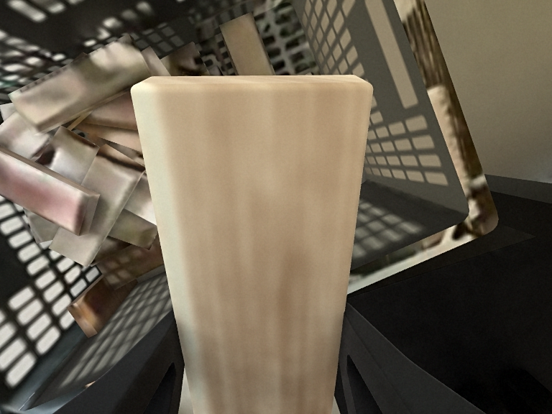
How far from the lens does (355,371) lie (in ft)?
0.308

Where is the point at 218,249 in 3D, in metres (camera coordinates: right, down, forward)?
(-0.014, 0.010, 0.083)

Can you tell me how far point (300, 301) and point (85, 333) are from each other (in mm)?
437

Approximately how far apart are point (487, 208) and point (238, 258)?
0.288m

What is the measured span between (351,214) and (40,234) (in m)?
0.470

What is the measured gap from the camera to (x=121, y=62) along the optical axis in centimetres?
36.9

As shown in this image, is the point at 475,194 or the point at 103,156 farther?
the point at 103,156

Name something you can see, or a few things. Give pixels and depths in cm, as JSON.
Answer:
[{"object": "light wooden plank", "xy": [233, 164], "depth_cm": 7.3}]

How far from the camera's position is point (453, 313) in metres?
0.645

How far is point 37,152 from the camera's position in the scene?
0.396 meters

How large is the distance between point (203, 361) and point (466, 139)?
0.905 ft

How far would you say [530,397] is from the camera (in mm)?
615

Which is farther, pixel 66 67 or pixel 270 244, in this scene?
pixel 66 67

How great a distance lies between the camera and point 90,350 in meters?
0.391

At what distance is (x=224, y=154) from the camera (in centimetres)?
7.2

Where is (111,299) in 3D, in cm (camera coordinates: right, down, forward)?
(-23.5, 13.2, 48.7)

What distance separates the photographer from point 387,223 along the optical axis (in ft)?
1.197

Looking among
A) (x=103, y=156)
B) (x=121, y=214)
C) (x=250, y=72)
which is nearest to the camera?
(x=103, y=156)
